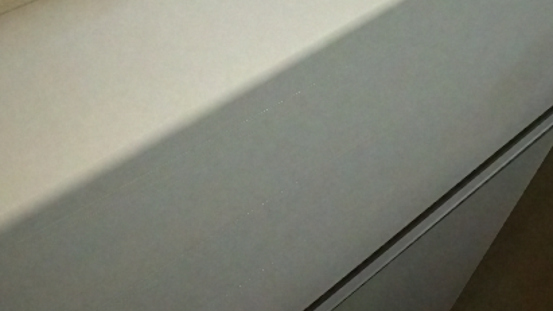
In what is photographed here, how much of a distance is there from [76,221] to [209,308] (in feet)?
0.256

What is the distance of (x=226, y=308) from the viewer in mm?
207

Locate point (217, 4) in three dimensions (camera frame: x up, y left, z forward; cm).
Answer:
(2.8, 1.1, 13.3)

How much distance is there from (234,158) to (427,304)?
1.259ft

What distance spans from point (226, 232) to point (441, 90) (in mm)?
84

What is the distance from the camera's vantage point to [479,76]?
0.755 ft

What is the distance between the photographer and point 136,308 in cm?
16.7

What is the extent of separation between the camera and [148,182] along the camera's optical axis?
13.5cm

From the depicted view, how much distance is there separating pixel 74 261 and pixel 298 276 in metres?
0.109

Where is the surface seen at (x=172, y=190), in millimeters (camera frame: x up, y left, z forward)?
(-7, 20, 143)

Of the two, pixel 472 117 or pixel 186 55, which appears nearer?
pixel 186 55

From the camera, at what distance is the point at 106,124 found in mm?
123

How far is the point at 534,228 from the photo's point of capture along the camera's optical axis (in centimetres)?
144.8

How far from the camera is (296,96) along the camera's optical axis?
0.498 ft

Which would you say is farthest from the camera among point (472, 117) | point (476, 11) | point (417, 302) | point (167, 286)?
point (417, 302)

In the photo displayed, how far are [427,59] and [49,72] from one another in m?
0.105

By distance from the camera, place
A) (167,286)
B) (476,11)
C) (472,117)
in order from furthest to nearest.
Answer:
(472,117) > (476,11) > (167,286)

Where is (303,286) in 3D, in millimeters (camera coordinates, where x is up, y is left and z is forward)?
(-44, -9, 244)

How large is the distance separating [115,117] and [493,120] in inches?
7.58

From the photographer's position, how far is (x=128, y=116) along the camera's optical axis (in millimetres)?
125

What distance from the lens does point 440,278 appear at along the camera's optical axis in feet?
1.525

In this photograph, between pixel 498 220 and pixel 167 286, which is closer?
pixel 167 286

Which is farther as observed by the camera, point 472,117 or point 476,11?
point 472,117
